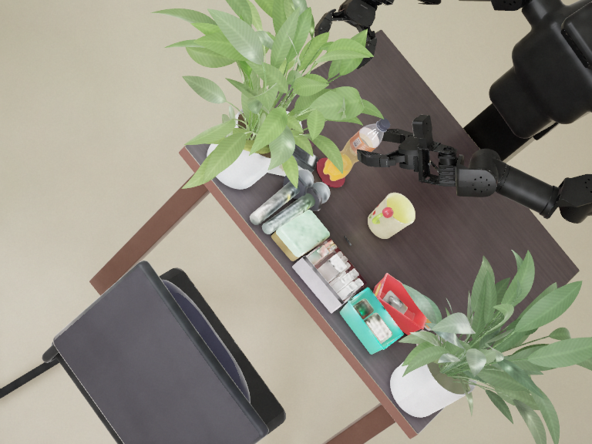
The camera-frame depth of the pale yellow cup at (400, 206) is 12.8 ft.
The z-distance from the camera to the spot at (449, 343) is 11.5 ft.
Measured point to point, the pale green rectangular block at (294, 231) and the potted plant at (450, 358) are 1.7 ft apart.
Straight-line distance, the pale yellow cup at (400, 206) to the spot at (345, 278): 1.1 ft.
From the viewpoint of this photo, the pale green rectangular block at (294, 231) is 12.1 ft away.
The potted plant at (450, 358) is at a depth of 11.2 ft.
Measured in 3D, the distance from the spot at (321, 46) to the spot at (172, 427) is 3.0 ft.
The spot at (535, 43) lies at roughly 12.8 ft from the camera.
